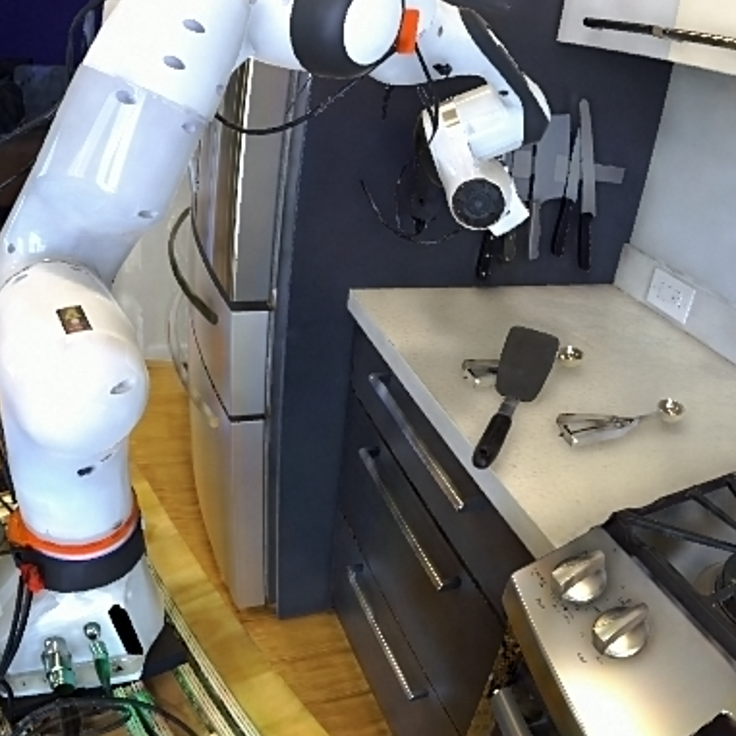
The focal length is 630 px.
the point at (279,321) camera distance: 1.16m.
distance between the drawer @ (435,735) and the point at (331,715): 0.39m.
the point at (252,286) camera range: 1.11m.
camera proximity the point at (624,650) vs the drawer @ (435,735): The point at (624,650).
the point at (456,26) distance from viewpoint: 0.58m.
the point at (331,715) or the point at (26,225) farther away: The point at (331,715).
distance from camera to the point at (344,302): 1.16m.
